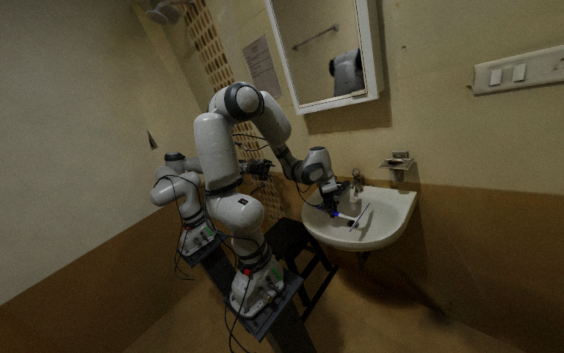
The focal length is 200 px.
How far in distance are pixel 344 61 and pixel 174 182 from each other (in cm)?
93.6

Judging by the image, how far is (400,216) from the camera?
81.0cm

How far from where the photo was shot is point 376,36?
26.82 inches

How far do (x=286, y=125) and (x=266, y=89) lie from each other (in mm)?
601

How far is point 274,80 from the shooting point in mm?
1097

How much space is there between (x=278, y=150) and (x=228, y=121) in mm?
272

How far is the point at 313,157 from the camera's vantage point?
804 mm

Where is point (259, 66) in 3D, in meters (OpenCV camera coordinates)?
(-0.126, -0.620, 1.116)

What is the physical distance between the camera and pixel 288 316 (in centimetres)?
77.9

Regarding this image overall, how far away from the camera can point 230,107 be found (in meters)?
0.522

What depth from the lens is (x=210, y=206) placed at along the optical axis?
0.629 metres

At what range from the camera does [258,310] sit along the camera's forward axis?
0.666m

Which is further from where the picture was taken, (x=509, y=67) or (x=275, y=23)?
(x=275, y=23)

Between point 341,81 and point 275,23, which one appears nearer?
point 341,81

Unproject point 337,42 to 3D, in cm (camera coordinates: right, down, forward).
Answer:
(19.5, -47.1, 69.4)

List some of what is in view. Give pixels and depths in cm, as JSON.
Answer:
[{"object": "metal wall-mounted holder", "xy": [402, 156], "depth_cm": 83.4}, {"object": "wall switch plate", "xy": [536, 68], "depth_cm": 51.2}, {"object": "white framed mirror cabinet", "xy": [369, 33], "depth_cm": 62.5}, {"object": "mirror cabinet door", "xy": [315, 34], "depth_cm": 73.0}, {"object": "shower fixture", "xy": [155, 18], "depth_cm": 108.8}]

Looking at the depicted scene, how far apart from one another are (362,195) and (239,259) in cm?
66.2

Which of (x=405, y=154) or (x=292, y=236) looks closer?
(x=405, y=154)
